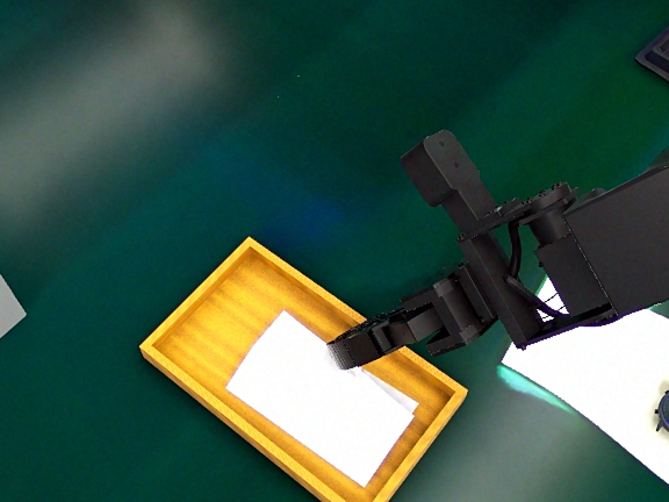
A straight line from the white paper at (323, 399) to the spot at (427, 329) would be 15.1 centimeters long.
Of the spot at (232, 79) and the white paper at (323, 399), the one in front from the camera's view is the white paper at (323, 399).
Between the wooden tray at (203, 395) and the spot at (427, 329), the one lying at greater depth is the wooden tray at (203, 395).
